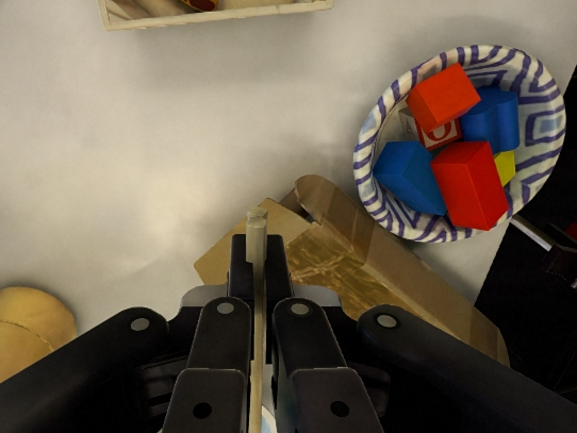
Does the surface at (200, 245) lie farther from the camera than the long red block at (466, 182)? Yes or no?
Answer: Yes.
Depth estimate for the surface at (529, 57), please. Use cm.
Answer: About 27.2 cm from the camera.
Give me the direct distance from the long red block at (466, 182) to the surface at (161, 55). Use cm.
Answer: That's roughly 23.8 cm.
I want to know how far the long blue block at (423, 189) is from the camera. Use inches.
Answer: About 11.8 in from the camera.
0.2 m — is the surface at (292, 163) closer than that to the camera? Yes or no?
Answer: No.
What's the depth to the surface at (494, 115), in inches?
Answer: The depth is 11.2 in.
